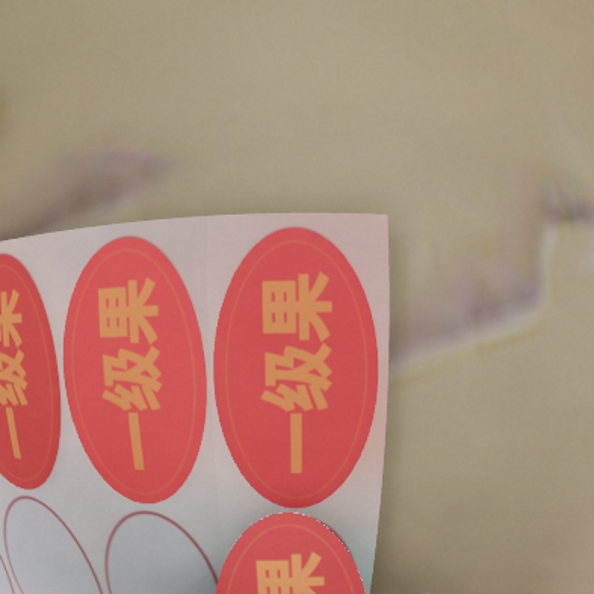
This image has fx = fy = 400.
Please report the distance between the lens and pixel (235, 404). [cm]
7.8 cm

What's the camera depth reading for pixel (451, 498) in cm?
8.3 cm

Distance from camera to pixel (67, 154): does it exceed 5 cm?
Yep

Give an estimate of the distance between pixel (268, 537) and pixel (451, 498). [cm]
4.6 cm

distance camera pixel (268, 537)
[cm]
6.7 cm

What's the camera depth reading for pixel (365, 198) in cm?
8.2 cm

